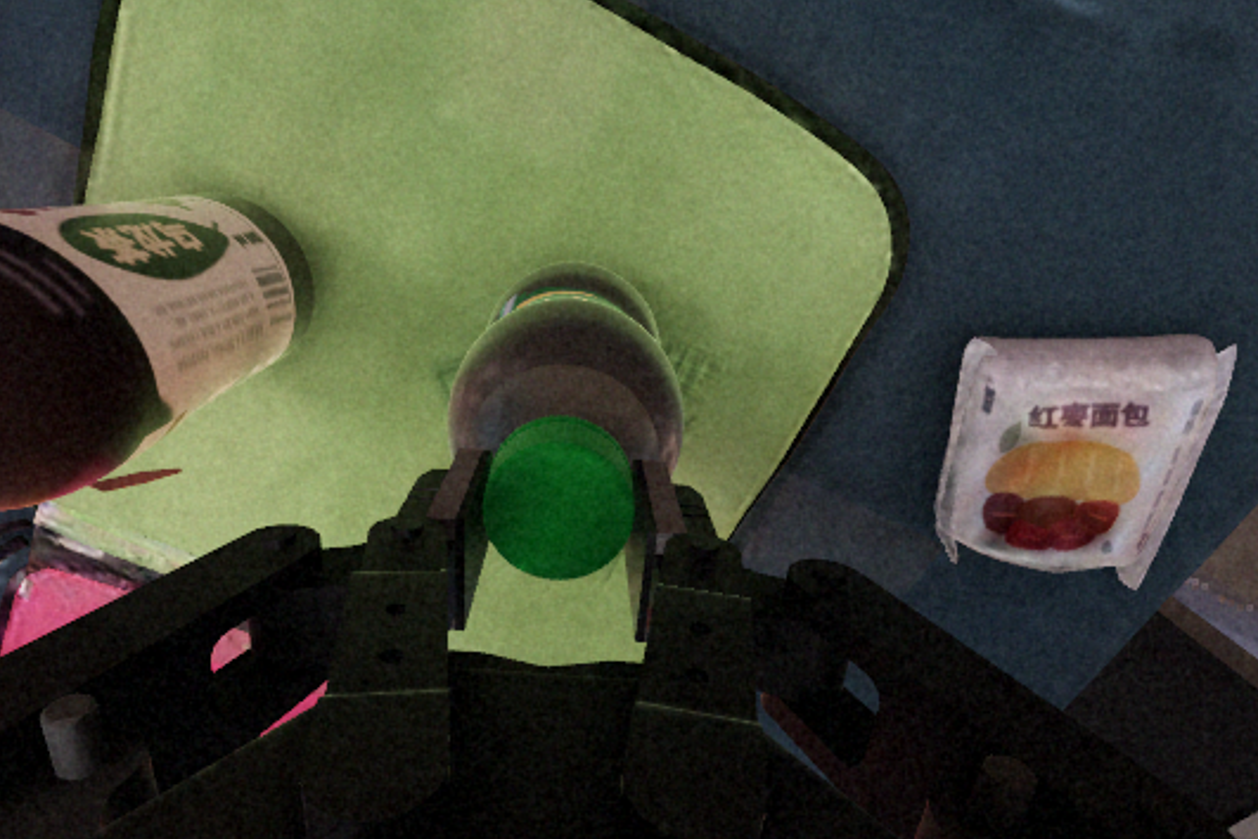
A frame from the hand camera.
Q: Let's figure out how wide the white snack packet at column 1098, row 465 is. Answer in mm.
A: Around 103 millimeters, I'd say.
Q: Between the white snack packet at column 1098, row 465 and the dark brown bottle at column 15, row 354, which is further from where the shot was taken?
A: the white snack packet
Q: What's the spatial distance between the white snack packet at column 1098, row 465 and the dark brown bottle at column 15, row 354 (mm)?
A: The distance is about 350 millimeters.
